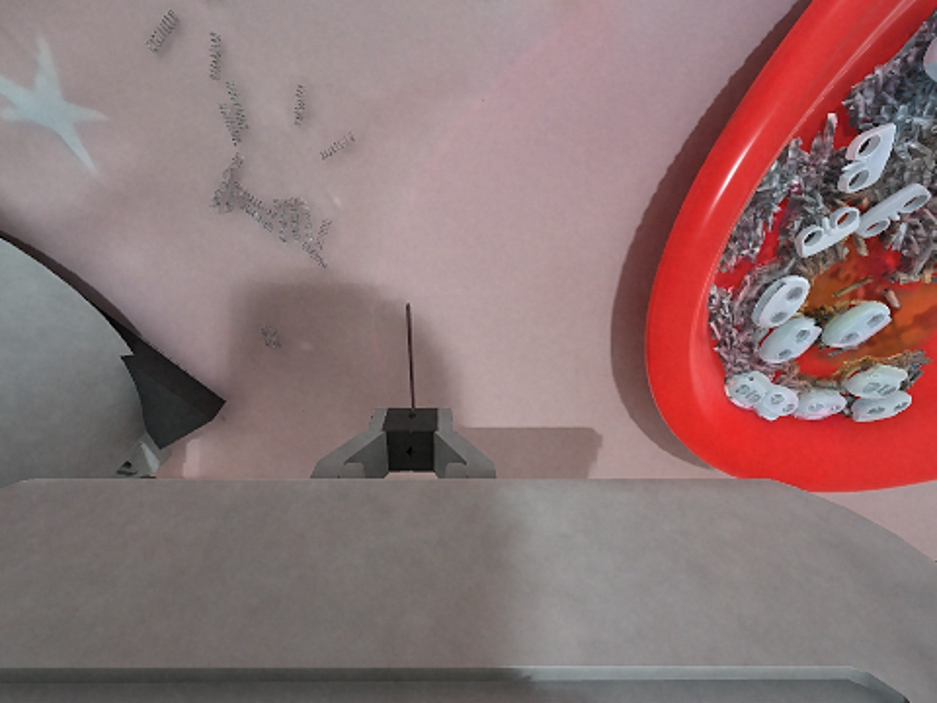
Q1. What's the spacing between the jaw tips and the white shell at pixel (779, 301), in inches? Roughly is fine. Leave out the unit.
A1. 6

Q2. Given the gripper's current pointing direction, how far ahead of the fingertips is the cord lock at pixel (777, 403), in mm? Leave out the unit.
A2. 32

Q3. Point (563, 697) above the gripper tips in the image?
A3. no

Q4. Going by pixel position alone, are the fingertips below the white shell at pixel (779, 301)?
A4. yes

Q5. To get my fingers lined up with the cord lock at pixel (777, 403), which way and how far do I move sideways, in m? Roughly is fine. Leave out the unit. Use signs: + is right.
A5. +0.18

